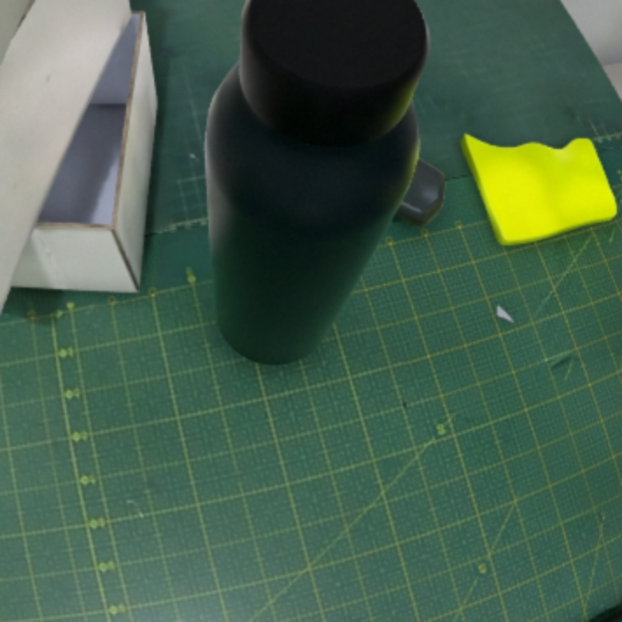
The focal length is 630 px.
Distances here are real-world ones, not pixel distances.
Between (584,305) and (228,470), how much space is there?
0.253 m

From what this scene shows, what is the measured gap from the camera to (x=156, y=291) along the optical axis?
0.372m

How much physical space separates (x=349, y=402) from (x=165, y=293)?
12.7 cm

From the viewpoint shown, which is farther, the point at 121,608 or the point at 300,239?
the point at 121,608

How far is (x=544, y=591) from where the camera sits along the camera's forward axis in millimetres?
345

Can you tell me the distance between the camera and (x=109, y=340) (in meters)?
0.359

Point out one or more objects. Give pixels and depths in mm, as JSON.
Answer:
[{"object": "neon yellow cloth", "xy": [528, 174], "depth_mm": 423}]

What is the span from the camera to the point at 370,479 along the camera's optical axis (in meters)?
0.355

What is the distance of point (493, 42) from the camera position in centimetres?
46.8

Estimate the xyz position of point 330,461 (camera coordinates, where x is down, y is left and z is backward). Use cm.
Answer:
(8.6, -1.2, -35.6)

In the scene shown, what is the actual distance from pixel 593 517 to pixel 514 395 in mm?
97

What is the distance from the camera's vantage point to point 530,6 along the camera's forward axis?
0.489 metres

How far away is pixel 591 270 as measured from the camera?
41.4 centimetres

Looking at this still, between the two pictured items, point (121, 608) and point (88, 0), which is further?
point (121, 608)

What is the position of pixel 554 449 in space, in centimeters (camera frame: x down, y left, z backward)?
(9.0, -15.2, -37.3)

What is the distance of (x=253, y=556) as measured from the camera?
334 mm

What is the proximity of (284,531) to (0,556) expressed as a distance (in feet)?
0.528

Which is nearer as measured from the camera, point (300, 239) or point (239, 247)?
point (300, 239)
